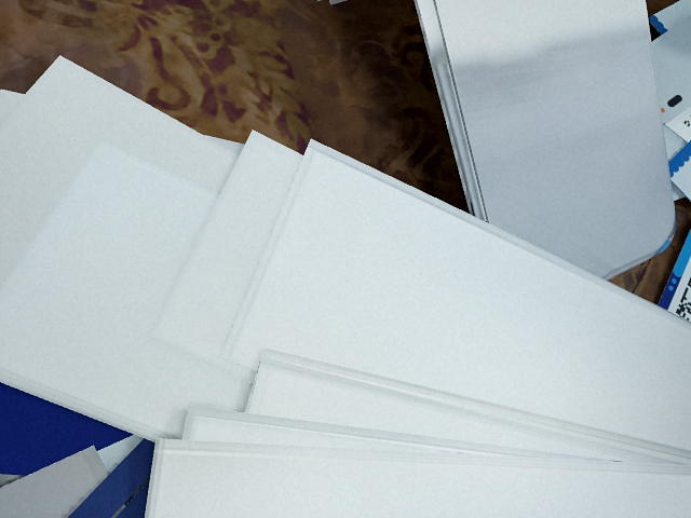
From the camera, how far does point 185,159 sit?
214 millimetres

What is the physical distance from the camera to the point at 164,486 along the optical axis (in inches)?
6.74

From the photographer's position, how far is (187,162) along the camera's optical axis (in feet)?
0.70

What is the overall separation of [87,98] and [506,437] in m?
0.20

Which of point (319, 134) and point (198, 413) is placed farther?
point (319, 134)

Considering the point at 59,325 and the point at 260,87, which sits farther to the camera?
the point at 260,87

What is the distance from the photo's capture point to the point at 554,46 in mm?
232

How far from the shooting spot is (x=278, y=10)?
0.28 metres

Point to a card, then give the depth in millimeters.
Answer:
[570,334], 231 millimeters

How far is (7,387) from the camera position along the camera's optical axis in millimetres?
180

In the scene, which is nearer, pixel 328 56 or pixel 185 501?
pixel 185 501

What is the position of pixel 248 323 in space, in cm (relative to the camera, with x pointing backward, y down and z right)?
(-19.8, 2.2, -3.4)

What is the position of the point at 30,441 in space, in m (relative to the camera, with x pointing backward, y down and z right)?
(-0.178, 0.057, -0.099)

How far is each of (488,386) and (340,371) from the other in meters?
0.06

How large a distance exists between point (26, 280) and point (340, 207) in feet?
0.36

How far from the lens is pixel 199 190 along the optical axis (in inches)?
8.29

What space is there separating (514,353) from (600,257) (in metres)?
0.08

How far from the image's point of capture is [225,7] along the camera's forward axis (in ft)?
0.91
